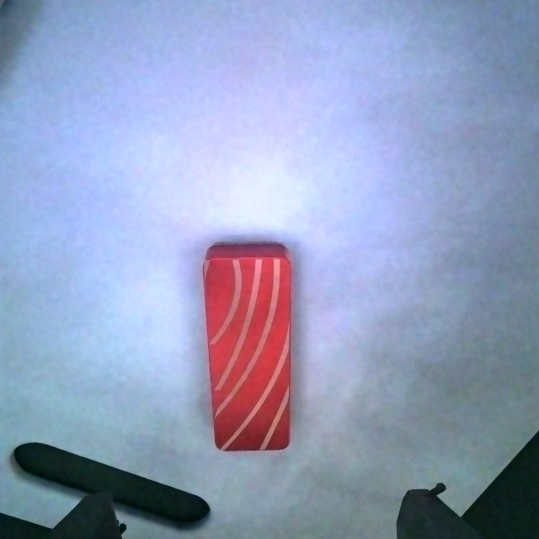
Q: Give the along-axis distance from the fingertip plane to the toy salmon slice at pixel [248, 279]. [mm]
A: 62 mm
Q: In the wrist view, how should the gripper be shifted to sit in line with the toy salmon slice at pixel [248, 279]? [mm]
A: left by 5 mm, up by 23 mm
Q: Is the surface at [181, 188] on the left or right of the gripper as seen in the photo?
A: left
